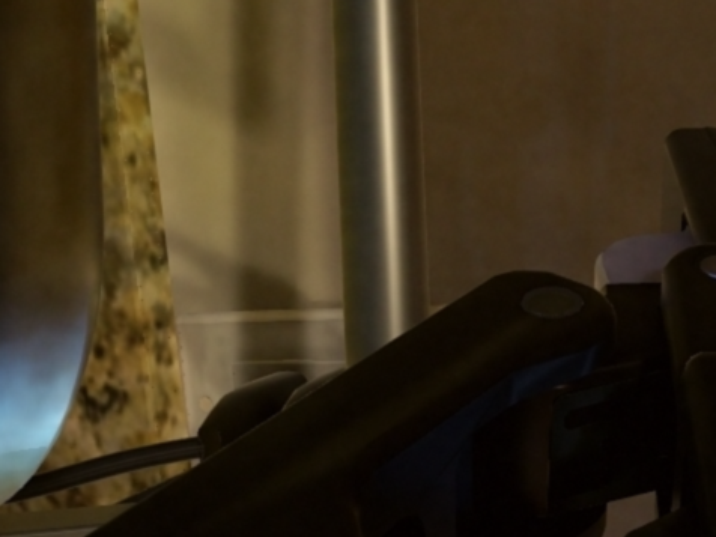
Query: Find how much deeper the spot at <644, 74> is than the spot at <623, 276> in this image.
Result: Roughly 9.8 inches.
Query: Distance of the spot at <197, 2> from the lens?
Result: Roughly 18.1 inches.
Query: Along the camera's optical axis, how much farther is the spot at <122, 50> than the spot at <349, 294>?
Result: Roughly 7.2 inches.
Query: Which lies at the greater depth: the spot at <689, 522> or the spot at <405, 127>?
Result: The spot at <405, 127>.
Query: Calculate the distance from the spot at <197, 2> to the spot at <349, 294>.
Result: Roughly 8.5 inches.
